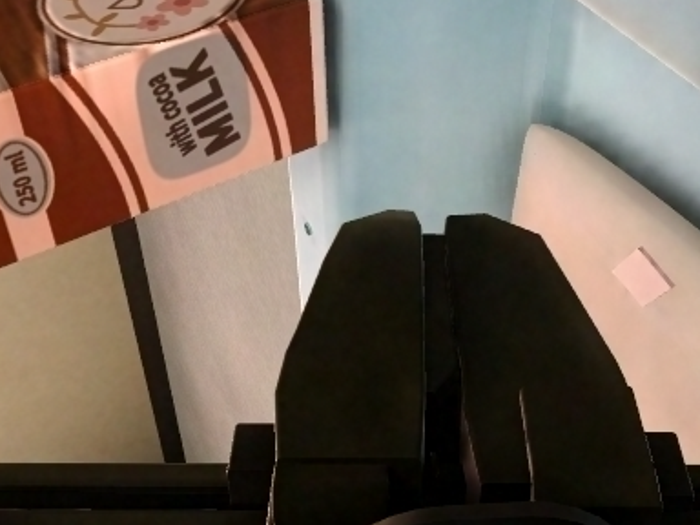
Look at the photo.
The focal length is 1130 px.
measured depth of the surface at x=298, y=216 ... 291 millimetres
the surface at x=651, y=485 depth ... 100 millimetres
distance from camera to the surface at x=319, y=502 ... 102 millimetres
closer one (the surface at x=496, y=205, the surface at x=201, y=179) ... the surface at x=201, y=179
distance camera to the surface at x=252, y=505 ... 114 millimetres
the surface at x=642, y=389 camera depth ... 253 millimetres
range the surface at x=201, y=179 to the surface at x=319, y=502 ... 142 millimetres
